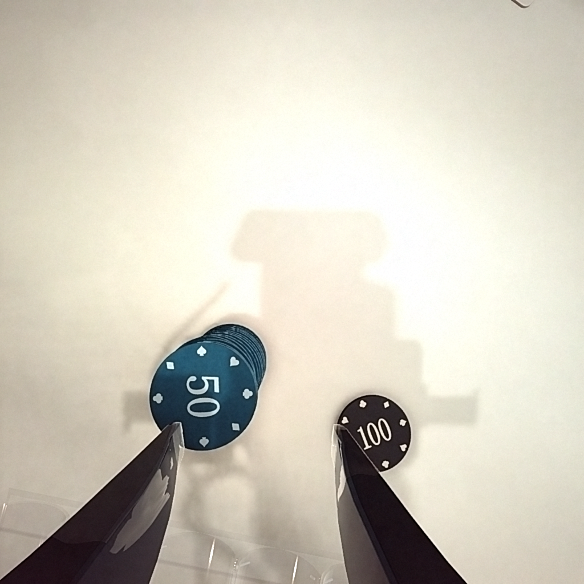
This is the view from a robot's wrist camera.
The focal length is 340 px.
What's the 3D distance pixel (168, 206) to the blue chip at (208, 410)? about 0.116 m
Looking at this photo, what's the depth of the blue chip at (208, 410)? about 0.123 m
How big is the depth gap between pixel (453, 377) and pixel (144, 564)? about 0.105 m
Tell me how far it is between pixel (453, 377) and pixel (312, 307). about 0.084 m
